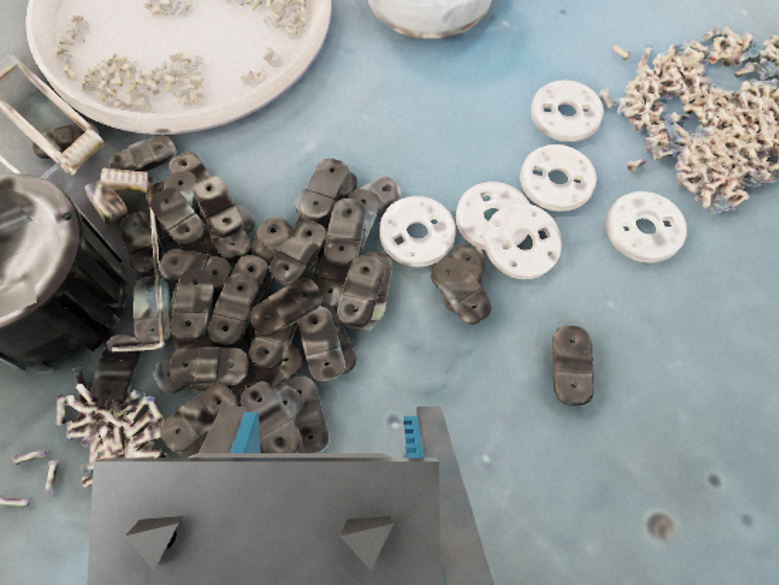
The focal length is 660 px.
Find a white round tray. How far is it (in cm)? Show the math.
Location: (228, 31)
Edges: (31, 53), (318, 53)
Span in pixels = 318 - 31 = 287 px
True span ≈ 10.9 cm
Distance = focal length * true span / span in pixels = 660 * 10.9 / 287 = 25.1 cm
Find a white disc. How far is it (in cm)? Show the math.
Location: (662, 208)
Edges: (618, 199), (673, 254)
Span in pixels = sqrt((673 - 618)^2 + (254 - 199)^2) = 78 px
True span ≈ 2.5 cm
Distance = focal length * true span / span in pixels = 660 * 2.5 / 78 = 21.2 cm
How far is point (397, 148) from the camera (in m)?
0.238
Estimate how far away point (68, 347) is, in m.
0.200
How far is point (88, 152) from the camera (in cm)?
22.9
